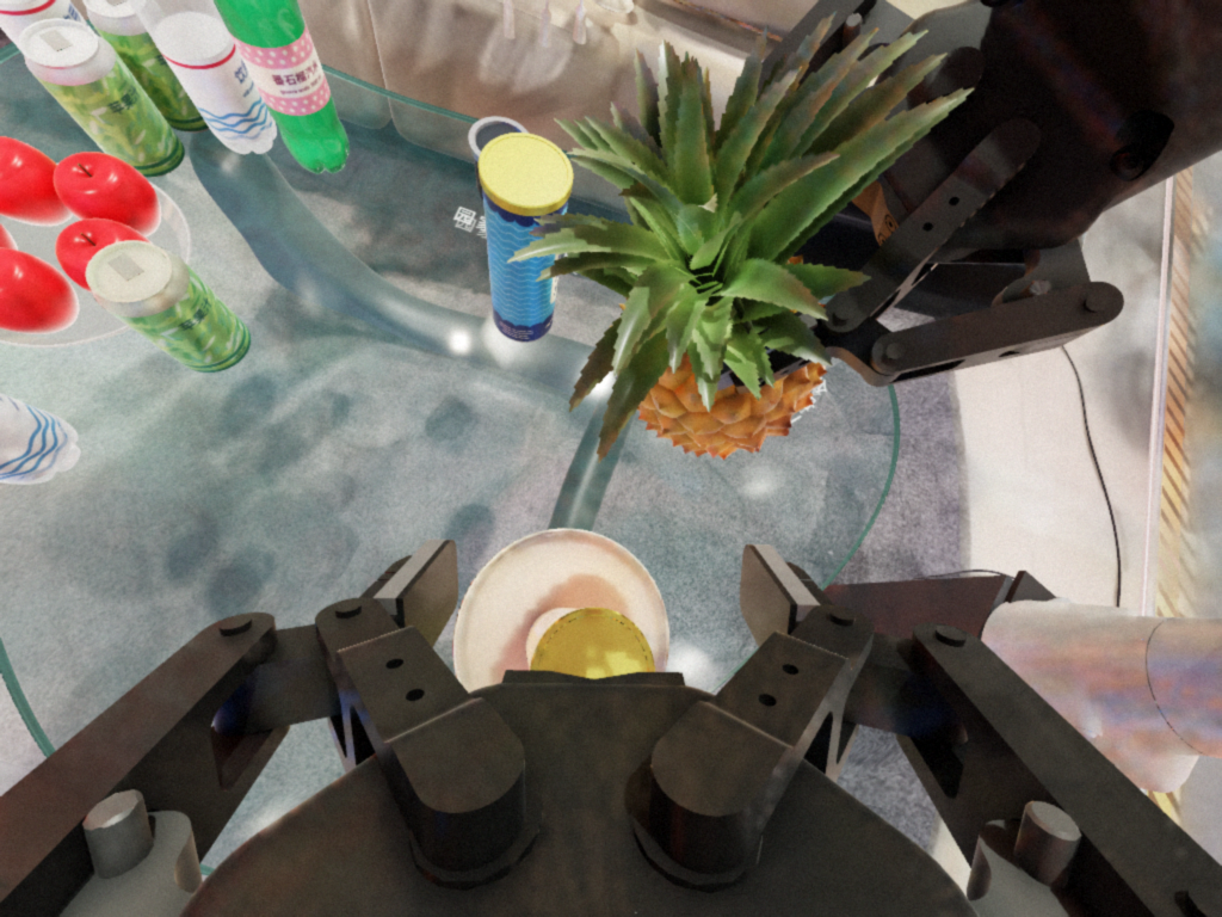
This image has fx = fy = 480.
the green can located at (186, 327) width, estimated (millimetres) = 72
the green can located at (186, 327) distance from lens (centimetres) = 40.6
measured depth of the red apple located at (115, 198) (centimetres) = 44.1
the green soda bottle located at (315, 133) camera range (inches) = 19.8
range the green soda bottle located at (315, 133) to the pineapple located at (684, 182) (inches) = 22.5
